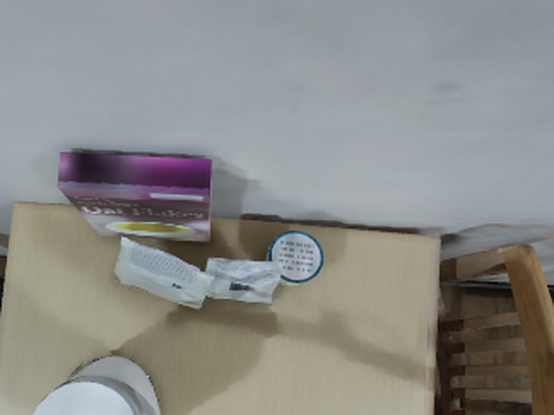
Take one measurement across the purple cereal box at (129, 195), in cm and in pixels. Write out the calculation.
Physical span ≈ 19.0 cm
Opposite edges: (61, 192), (209, 200)
Span in the image = √((209 − 61)² + (200 − 192)²) = 148 px
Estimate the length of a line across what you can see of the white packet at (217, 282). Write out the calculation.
Physical span ≈ 25.6 cm
Opposite edges: (116, 267), (273, 291)
Span in the image = √((273 − 116)² + (291 − 267)²) = 159 px
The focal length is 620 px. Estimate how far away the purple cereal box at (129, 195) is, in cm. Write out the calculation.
Distance from the camera = focal length × physical span ÷ span in the image = 620 × 19.0 ÷ 148 = 79.6 cm
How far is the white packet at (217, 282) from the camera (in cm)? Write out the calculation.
Distance from the camera = focal length × physical span ÷ span in the image = 620 × 25.6 ÷ 159 = 99.8 cm
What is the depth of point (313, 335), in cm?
108.5
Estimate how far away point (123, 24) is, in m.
0.483
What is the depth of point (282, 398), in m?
1.071
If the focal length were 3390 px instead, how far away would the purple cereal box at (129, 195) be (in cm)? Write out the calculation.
Distance from the camera = focal length × physical span ÷ span in the image = 3390 × 19.0 ÷ 148 = 435.2 cm
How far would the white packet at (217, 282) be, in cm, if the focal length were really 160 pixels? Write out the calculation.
Distance from the camera = focal length × physical span ÷ span in the image = 160 × 25.6 ÷ 159 = 25.8 cm
